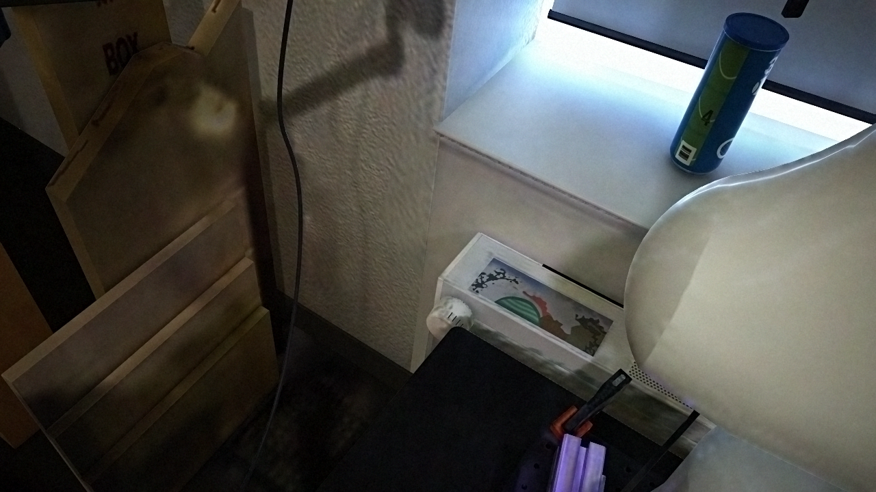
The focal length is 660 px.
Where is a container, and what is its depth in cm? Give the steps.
Position in the image: (728, 89)
Edges: (695, 90), (745, 116)
Apparent span = √((745 − 695)² + (116 − 90)²) = 56 px
Physical span ≈ 7.2 cm
Depth = focal length × physical span / apparent span = 660 × 7.2 / 56 = 84.9 cm
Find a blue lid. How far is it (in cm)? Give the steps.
Position in the image: (749, 31)
Edges: (725, 21), (787, 41)
Apparent span = √((787 − 725)² + (41 − 21)²) = 65 px
Physical span ≈ 7.5 cm
Depth = focal length × physical span / apparent span = 660 × 7.5 / 65 = 76.2 cm
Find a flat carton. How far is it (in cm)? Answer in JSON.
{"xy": [187, 263], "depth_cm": 109.6}
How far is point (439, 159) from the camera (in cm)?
100.4
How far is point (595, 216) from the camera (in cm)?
90.3
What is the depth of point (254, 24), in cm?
105.1
